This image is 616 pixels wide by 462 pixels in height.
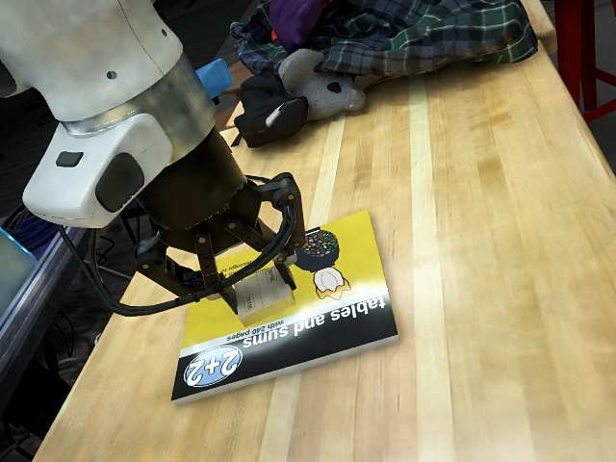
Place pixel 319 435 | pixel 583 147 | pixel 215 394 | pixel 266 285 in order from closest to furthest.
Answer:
pixel 319 435
pixel 266 285
pixel 215 394
pixel 583 147

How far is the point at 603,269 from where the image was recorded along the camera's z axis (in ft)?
1.382

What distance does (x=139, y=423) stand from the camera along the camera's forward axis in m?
0.487

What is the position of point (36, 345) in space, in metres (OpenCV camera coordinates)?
(-0.346, 0.145, 0.638)

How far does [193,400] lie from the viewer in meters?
0.483

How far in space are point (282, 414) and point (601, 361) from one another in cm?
25.3

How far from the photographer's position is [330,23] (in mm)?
863

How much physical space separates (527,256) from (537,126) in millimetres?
219

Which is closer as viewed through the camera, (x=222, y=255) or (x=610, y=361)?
(x=610, y=361)

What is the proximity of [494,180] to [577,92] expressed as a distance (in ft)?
4.888

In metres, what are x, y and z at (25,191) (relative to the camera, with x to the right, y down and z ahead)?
(-0.166, -0.024, 0.295)

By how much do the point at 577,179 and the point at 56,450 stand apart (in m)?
0.593

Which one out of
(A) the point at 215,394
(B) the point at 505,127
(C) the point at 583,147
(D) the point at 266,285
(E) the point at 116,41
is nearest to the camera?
(E) the point at 116,41

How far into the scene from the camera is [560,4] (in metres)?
1.637

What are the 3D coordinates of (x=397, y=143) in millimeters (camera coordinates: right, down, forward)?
(123, -121, 694)

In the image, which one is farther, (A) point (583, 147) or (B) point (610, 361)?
(A) point (583, 147)

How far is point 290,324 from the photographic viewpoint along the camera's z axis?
0.497 meters

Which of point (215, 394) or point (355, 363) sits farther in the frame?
point (215, 394)

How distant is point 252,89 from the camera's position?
0.875 m

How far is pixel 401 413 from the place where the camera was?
15.44 inches

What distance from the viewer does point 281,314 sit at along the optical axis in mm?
513

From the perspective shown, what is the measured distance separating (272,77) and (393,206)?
15.31 inches

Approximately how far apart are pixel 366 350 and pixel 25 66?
1.102 ft
